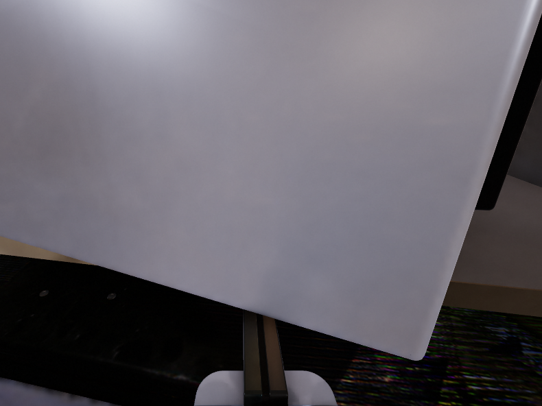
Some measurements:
further back: the surface at (320,154) or the surface at (45,153): surface at (45,153)
depth separation the surface at (305,97) to the surface at (73,242) (cm): 4.3
the surface at (250,218) observed depth (cm): 7.5
depth of the surface at (266,402) (cm): 6.8
measured depth of the surface at (278,173) (cm): 6.7
spatial distance the surface at (73,242) to the surface at (278,173) (cm): 9.7
real distance the surface at (266,402) to the surface at (305,97) (cm): 7.5
